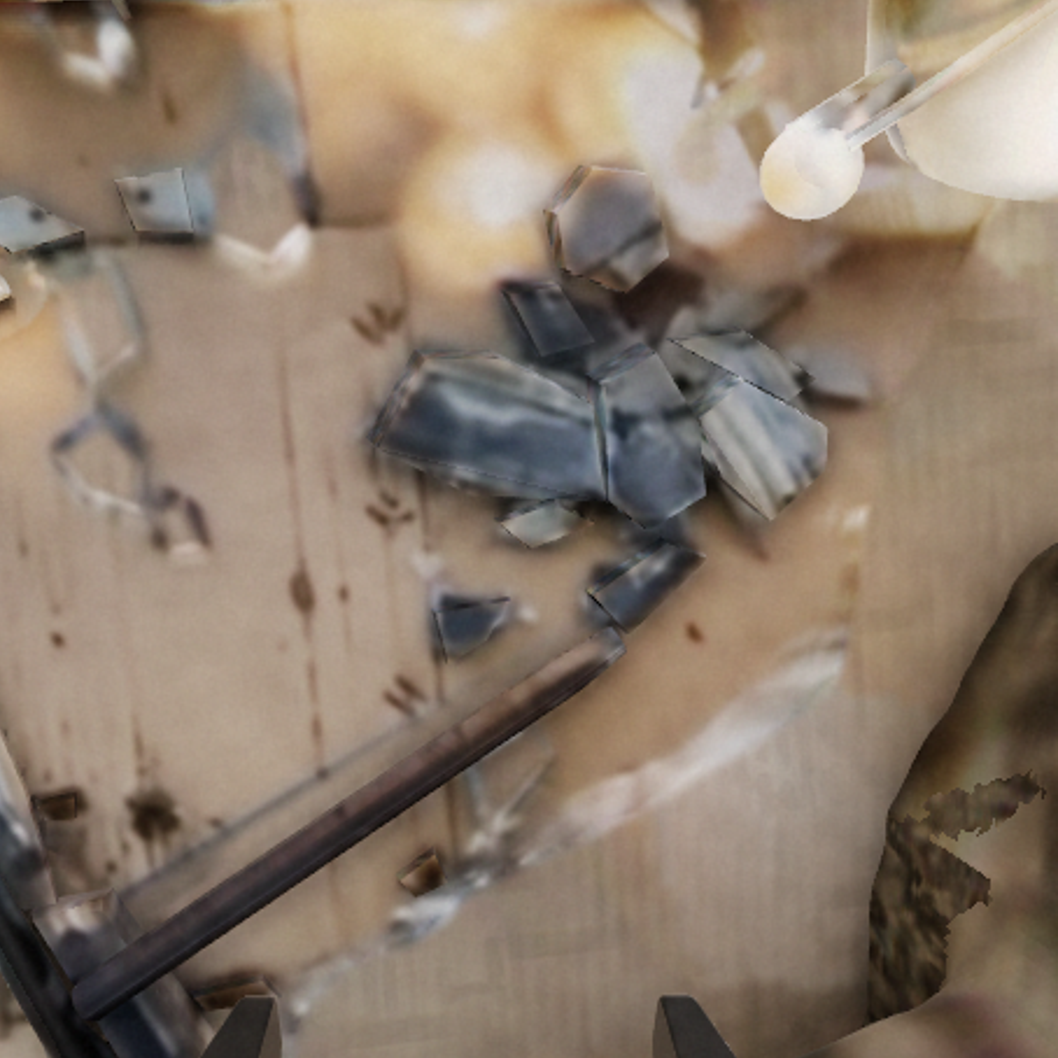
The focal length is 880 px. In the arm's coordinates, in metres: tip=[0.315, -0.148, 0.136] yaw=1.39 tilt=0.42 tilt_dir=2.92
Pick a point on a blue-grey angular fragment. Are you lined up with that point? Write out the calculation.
Blue-grey angular fragment: pixel (516, 443)
Spot straight below the gripper: (451, 674)
Offset right in the picture ≈ 0.023 m
Offset up in the picture ≈ 0.087 m
Picture right, in the arm's axes = (cos(yaw), sin(yaw)) = (cos(1.39), sin(1.39)) = (0.180, 0.984)
Picture up, in the arm's axes = (-sin(yaw), cos(yaw)) = (-0.984, 0.180)
Move = offset right × picture right + offset up × picture up = 0.023 × (0.180, 0.984) + 0.087 × (-0.984, 0.180) = (-0.081, 0.038) m
Target = tip + move = (0.315, -0.148) + (-0.081, 0.038) = (0.234, -0.110) m
Length of the move = √((-0.081)² + 0.038²) = 0.089 m
Lined up (within 0.02 m)? 0.089 ≥ 0.02, so no
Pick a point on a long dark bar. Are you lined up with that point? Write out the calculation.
Long dark bar: pixel (280, 863)
Spot straight below the gripper: (451, 674)
Offset right in the picture ≈ -0.061 m
Offset up in the picture ≈ -0.062 m
Picture right, in the arm's axes = (cos(yaw), sin(yaw)) = (cos(1.39), sin(1.39)) = (0.180, 0.984)
Picture up, in the arm's axes = (-sin(yaw), cos(yaw)) = (-0.984, 0.180)
Move = offset right × picture right + offset up × picture up = -0.061 × (0.180, 0.984) + (-0.062) × (-0.984, 0.180) = (0.050, -0.071) m
Target = tip + move = (0.315, -0.148) + (0.050, -0.071) = (0.365, -0.219) m
Length of the move = √(0.050² + (-0.071)²) = 0.087 m
Lined up (within 0.02 m)? 0.087 ≥ 0.02, so no
